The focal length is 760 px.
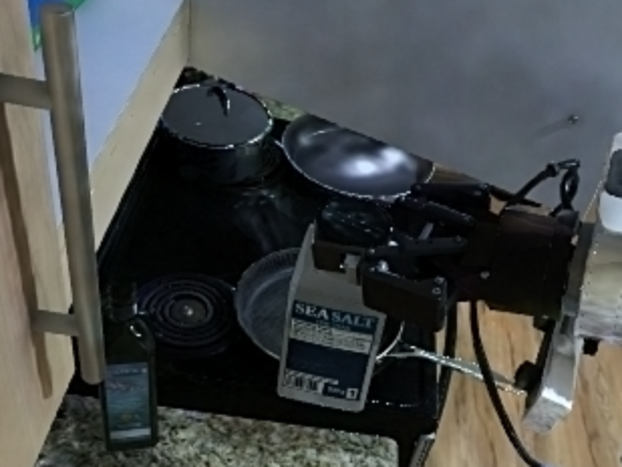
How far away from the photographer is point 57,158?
12.45 inches

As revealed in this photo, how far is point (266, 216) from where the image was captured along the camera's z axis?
146.0cm

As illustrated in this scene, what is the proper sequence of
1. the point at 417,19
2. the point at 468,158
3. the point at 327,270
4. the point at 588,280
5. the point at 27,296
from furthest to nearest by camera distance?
the point at 468,158 → the point at 417,19 → the point at 327,270 → the point at 588,280 → the point at 27,296

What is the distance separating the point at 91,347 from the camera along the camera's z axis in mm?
388

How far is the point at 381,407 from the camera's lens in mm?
1137

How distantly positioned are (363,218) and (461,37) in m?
0.194

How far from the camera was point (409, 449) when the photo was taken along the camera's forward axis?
1188mm

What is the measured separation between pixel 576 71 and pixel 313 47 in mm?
233

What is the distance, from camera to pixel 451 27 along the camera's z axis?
0.623 metres

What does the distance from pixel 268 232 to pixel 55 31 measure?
3.765ft

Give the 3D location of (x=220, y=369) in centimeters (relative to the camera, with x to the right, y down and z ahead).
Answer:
(-13.4, 20.8, 116.9)

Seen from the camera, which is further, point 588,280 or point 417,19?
point 417,19

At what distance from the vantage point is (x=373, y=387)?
117.5cm

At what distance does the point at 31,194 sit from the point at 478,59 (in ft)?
1.294

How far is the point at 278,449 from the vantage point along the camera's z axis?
1127mm

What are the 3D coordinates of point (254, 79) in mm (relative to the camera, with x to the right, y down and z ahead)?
(-50, -144, 743)
